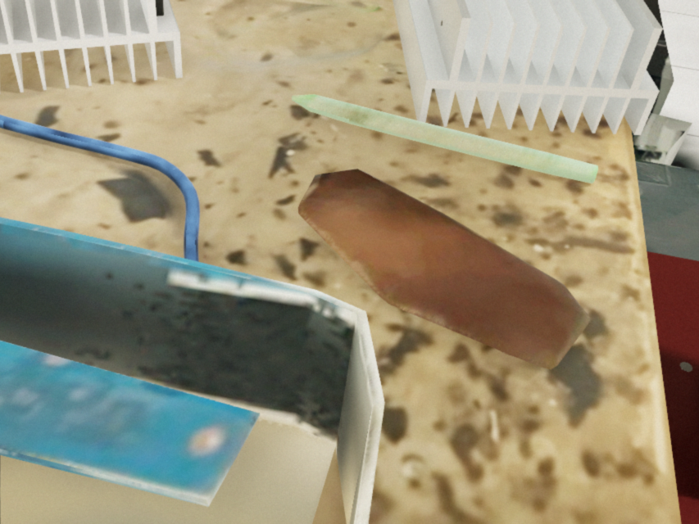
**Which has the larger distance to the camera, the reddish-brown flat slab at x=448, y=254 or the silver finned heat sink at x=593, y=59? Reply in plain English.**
The silver finned heat sink is the farther one.

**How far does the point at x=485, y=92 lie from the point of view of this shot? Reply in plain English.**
35.1cm, roughly.

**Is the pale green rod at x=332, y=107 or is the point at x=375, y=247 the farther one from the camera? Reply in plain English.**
The pale green rod at x=332, y=107 is deeper.

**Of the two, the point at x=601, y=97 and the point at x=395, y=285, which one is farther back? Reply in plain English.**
The point at x=601, y=97.

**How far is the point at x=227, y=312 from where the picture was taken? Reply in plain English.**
Maybe 20.2cm.

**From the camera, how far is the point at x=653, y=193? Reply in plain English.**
Somewhere near 139.8cm.

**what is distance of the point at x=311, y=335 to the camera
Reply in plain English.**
I'd estimate 20.1cm.

